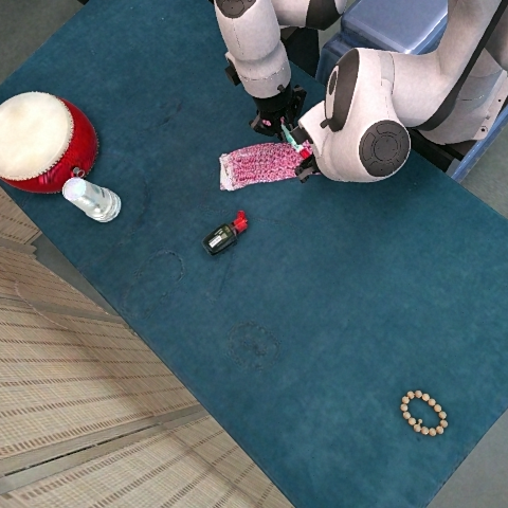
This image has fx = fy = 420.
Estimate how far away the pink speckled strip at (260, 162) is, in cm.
94.5
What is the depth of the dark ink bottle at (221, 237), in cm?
92.1
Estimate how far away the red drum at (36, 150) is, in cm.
93.8
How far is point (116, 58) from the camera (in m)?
1.080
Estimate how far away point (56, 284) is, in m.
1.590
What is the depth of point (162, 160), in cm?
99.5
